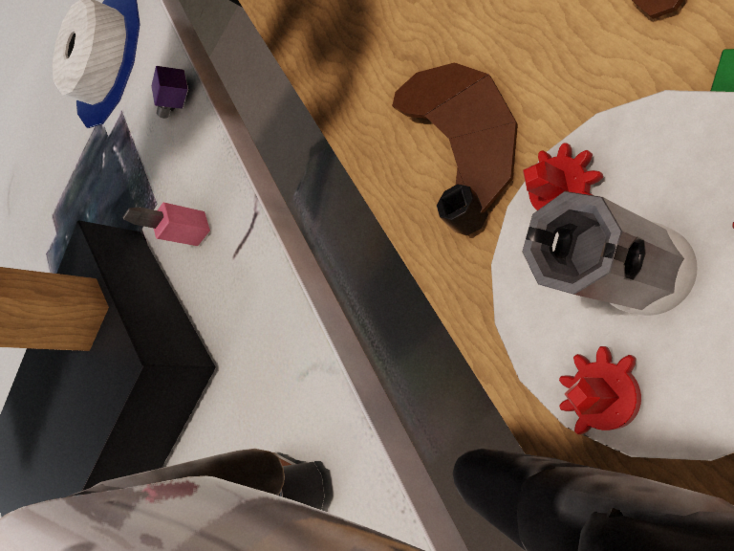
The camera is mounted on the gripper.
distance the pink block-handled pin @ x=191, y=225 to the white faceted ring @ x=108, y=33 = 207 mm
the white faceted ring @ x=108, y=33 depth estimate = 445 mm
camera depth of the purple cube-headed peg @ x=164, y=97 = 369 mm
